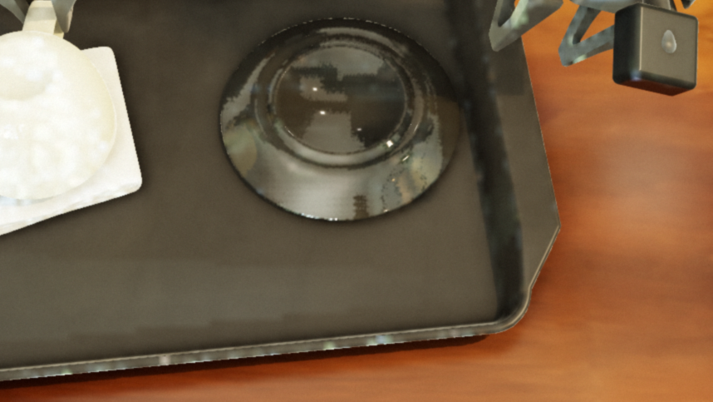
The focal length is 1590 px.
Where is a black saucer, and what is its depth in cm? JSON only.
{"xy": [337, 143], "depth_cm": 99.9}
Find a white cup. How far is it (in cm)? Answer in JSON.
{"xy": [51, 142], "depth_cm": 94.8}
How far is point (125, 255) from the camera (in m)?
0.985
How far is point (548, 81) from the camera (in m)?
1.052
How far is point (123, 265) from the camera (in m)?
0.981
